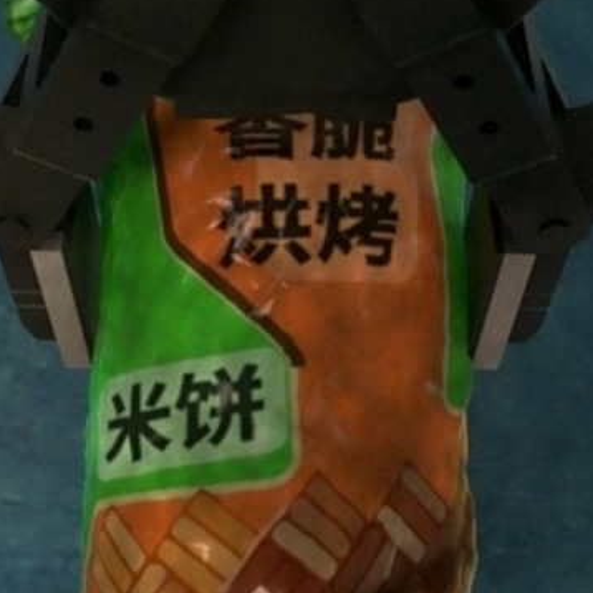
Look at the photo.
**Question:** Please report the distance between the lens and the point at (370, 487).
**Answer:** 174 millimetres

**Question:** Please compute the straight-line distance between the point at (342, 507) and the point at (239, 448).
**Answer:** 19 millimetres

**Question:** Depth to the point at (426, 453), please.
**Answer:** 185 millimetres

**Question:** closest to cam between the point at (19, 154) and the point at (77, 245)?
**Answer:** The point at (19, 154)

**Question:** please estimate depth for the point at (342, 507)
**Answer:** 169 millimetres

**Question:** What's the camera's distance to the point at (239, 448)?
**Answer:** 167 millimetres

